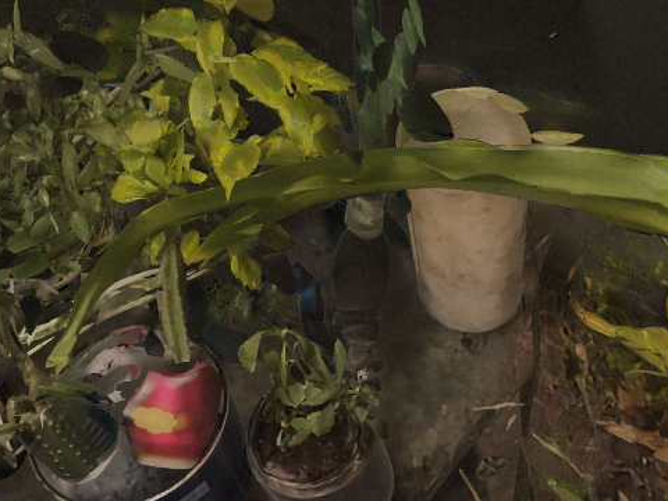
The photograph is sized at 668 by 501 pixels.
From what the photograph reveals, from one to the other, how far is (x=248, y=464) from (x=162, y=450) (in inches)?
3.20

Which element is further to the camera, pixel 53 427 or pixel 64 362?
pixel 64 362

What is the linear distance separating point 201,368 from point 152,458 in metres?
0.075

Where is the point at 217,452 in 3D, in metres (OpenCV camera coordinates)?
(-0.087, 0.152, 0.748)

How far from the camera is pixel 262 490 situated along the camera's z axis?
847 millimetres

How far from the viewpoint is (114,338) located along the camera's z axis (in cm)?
82.0

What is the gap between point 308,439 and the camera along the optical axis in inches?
30.83

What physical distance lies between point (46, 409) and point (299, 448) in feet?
0.641

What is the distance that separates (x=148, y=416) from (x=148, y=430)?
1.1 centimetres

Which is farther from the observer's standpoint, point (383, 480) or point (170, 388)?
point (383, 480)

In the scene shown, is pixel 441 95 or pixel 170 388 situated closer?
pixel 170 388

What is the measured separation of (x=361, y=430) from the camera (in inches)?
30.14

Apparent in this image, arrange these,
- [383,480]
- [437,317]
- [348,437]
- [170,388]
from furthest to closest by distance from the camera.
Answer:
[437,317]
[383,480]
[348,437]
[170,388]

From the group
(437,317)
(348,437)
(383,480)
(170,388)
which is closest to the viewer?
(170,388)

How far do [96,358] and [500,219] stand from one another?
35.3 centimetres

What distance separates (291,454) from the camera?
0.781 meters

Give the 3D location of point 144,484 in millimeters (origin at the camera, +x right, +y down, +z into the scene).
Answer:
(-150, 185, 790)

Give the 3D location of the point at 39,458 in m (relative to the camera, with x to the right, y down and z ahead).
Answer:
(-0.222, 0.157, 0.754)

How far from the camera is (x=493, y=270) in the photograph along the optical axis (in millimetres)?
889

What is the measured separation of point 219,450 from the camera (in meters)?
0.749

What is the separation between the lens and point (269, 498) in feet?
2.845

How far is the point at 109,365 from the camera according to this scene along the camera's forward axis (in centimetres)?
83.8

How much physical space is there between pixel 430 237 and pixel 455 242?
0.024 metres
